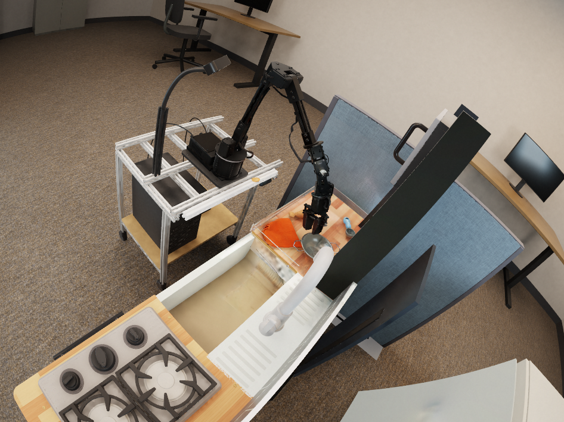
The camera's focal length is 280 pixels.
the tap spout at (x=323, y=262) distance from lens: 449 mm
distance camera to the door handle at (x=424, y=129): 432 mm
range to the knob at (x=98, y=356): 356 mm
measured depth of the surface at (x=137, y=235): 983 mm
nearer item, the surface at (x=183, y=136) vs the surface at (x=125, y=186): the surface at (x=125, y=186)
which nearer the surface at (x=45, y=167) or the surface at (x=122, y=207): the surface at (x=122, y=207)
